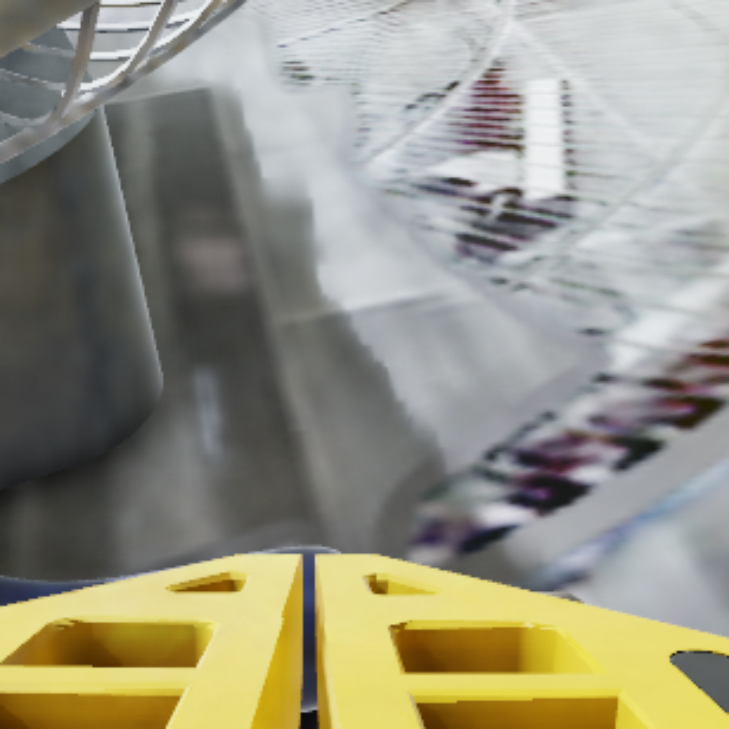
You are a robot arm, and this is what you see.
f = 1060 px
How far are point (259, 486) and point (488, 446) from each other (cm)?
3.8 cm

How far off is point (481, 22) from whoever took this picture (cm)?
34.1 cm

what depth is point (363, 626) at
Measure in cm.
7.1 cm

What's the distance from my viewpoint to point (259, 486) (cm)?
17.6 cm

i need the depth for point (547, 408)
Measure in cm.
18.5 cm

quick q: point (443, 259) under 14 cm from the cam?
no

